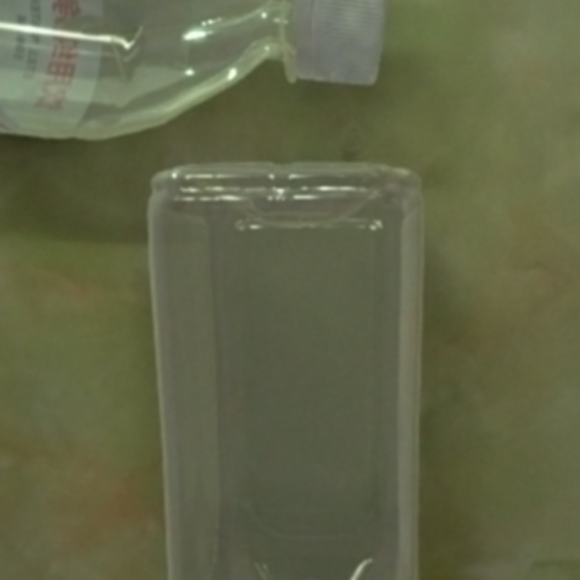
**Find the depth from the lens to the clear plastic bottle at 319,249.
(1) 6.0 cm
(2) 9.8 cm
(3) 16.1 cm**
(2) 9.8 cm

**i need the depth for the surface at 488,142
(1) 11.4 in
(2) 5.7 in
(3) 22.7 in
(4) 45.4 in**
(2) 5.7 in

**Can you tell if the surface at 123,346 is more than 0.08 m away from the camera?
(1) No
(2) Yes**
(2) Yes

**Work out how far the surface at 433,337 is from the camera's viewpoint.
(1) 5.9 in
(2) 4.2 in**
(1) 5.9 in

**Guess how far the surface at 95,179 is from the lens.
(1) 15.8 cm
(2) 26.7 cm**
(1) 15.8 cm

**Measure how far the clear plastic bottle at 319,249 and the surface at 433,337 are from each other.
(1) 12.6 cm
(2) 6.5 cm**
(2) 6.5 cm

